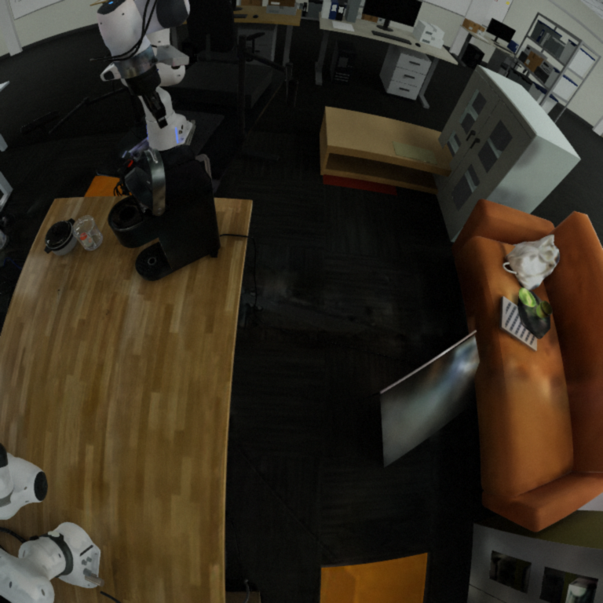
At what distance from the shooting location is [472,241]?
1648 mm

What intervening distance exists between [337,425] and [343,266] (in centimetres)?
94.6

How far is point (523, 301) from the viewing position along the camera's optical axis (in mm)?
1416

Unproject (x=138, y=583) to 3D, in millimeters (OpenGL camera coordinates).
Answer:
(-464, -803, -547)

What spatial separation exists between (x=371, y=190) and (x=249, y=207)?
1447 millimetres

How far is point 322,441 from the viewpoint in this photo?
4.874 feet

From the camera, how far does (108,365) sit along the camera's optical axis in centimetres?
80.7

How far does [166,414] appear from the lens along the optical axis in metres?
0.781

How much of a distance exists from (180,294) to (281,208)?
1.303 metres

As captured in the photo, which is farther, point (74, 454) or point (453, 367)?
point (453, 367)

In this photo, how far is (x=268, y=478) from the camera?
1.375 meters

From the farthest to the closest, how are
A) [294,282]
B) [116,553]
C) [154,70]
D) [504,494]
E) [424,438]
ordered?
1. [294,282]
2. [424,438]
3. [504,494]
4. [116,553]
5. [154,70]

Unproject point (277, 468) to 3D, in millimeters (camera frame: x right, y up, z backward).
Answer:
(-119, -826, -1402)

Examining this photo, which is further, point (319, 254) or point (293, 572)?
point (319, 254)

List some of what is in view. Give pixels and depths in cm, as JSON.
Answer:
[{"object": "black pot lid", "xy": [57, 229], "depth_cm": 87.0}, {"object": "flat rectangular slab", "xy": [512, 312], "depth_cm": 141.1}, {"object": "drip tray", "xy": [147, 264], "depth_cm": 95.5}, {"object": "cloth bag", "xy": [535, 255], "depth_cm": 153.9}, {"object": "black coffee machine", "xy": [159, 194], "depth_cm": 66.2}, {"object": "clear container", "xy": [89, 243], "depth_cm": 91.0}]

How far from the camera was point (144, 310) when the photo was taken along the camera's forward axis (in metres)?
0.894

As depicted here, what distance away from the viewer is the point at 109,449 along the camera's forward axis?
70.8 cm

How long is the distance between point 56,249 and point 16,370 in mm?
452
